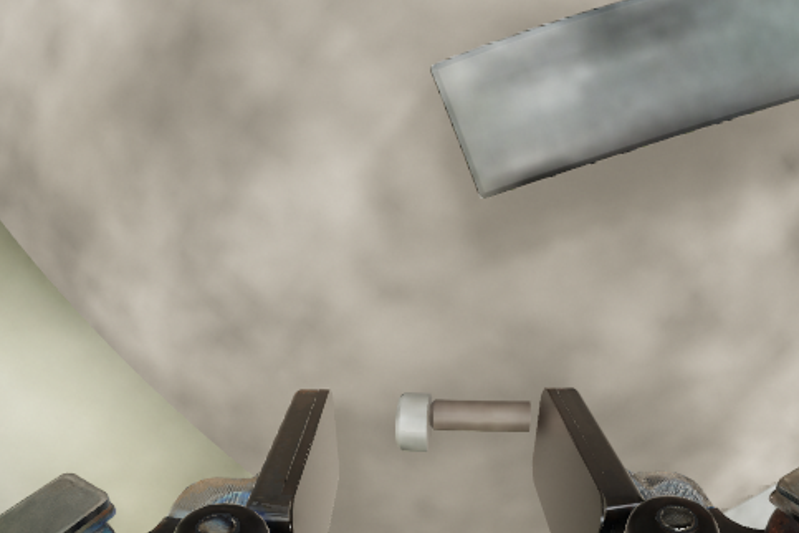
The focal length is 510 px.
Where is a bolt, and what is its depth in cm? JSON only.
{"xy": [419, 419], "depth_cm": 9.4}
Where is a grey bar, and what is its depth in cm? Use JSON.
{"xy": [725, 73], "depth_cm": 5.8}
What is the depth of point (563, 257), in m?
0.090
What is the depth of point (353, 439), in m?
0.113
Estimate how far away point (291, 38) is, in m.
0.082
